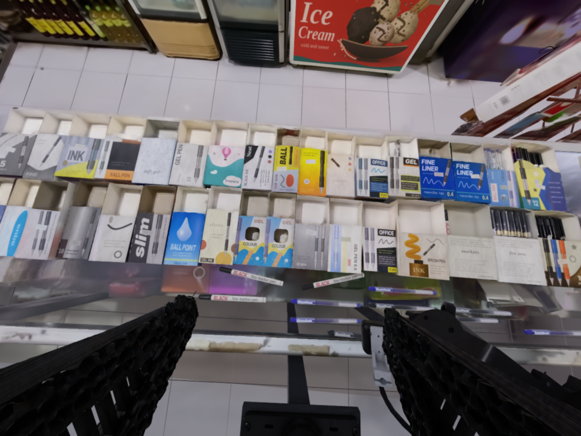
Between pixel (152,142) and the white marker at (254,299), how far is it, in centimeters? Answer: Roughly 40.2 cm
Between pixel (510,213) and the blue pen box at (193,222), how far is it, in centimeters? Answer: Roughly 68.1 cm
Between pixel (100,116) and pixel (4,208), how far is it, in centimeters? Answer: Roughly 26.0 cm
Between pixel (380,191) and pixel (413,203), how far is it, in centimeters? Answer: Roughly 8.1 cm
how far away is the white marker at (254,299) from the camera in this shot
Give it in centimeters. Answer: Roughly 36.7 cm
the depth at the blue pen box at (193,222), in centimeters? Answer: Roughly 38.1 cm
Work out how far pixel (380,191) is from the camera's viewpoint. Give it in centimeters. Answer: Roughly 40.6 cm
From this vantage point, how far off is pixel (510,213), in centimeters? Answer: Roughly 40.5 cm
